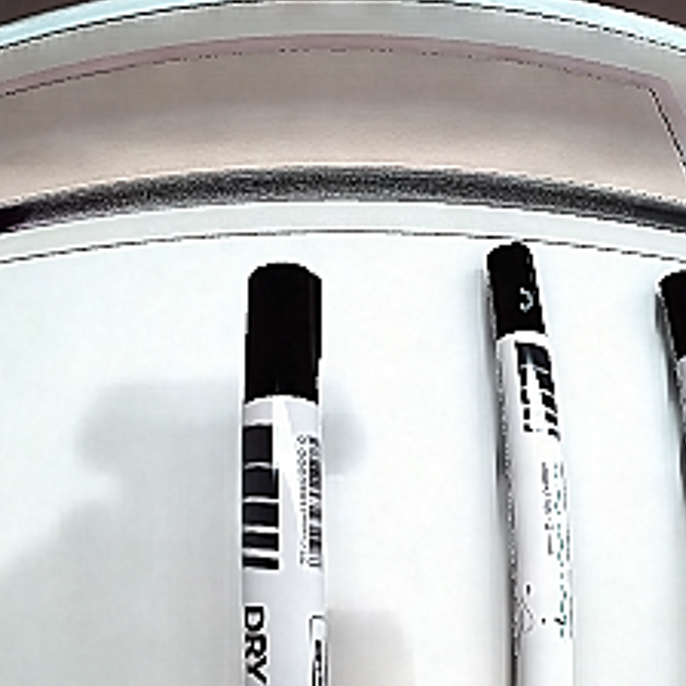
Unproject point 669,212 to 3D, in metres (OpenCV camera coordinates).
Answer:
(0.128, -0.059, 0.203)

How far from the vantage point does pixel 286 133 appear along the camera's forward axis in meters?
0.210

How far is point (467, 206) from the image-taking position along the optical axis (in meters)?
0.195

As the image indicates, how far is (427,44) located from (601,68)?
0.083 meters

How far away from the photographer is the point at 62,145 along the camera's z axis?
0.212 meters

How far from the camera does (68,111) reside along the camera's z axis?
0.728 feet

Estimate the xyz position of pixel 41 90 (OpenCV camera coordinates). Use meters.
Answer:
(-0.138, -0.127, 0.231)

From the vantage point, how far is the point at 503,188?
7.97 inches

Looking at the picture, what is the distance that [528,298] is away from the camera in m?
0.162

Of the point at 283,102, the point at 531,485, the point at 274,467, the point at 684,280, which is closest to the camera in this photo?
the point at 274,467

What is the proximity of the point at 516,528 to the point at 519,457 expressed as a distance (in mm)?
19

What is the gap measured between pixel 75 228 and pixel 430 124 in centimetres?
13.6

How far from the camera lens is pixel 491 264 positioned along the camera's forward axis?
0.174 metres

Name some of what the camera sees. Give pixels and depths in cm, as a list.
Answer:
- whiteboard marker [277, 451]: 10.1 cm

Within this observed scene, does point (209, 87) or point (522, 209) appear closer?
point (522, 209)

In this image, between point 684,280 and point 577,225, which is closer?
point 684,280

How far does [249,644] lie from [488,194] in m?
0.170

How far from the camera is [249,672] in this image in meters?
0.085
